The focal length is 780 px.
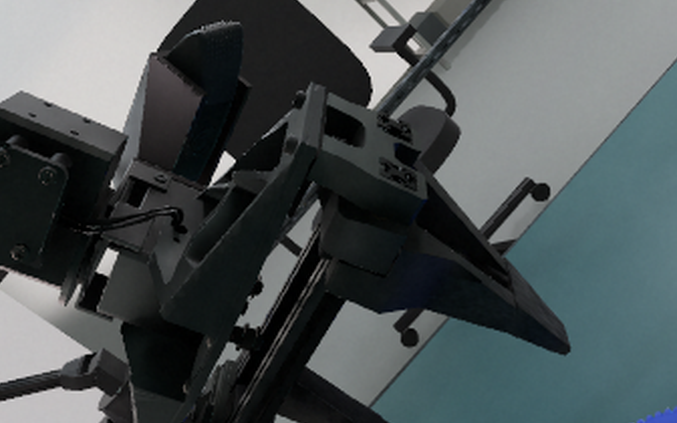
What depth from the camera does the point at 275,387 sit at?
25.4cm

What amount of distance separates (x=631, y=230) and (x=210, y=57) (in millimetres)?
360

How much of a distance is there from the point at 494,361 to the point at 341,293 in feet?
1.249

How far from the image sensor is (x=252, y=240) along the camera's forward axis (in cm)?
21.0

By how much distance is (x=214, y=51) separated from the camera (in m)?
0.306

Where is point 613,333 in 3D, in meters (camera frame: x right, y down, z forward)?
(0.176, 0.078, 0.485)

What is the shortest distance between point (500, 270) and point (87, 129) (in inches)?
5.37

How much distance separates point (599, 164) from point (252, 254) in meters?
0.500

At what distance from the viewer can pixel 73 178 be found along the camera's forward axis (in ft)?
0.741

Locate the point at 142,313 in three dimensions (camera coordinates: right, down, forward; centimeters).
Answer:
(-6.2, 3.2, 24.6)

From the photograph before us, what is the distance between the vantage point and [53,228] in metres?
0.219

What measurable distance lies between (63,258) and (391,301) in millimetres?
98

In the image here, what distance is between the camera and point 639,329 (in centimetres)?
46.8

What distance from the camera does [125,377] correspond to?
1101 millimetres

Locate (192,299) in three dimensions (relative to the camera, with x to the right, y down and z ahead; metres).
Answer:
(-0.040, 0.024, 0.215)

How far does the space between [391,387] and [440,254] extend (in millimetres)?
467

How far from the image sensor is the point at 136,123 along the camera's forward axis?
0.291 meters

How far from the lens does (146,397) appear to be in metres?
0.234
